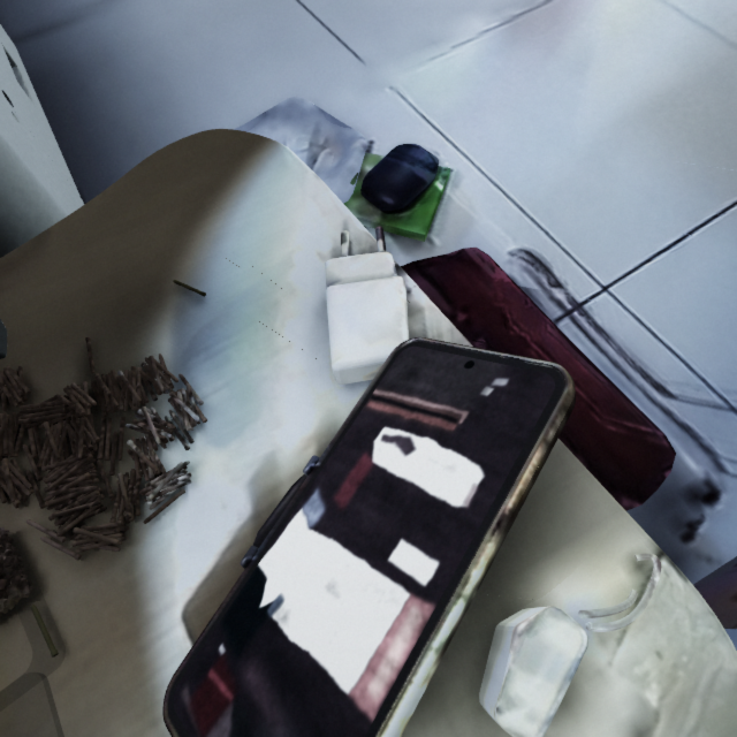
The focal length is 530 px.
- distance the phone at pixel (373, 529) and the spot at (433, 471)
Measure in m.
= 0.026
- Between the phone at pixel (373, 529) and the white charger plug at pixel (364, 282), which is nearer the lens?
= phone
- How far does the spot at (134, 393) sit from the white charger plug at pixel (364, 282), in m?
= 0.116
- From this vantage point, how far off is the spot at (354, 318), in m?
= 0.232
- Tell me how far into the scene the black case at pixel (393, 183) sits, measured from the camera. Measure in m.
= 0.561
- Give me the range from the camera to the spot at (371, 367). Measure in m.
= 0.226
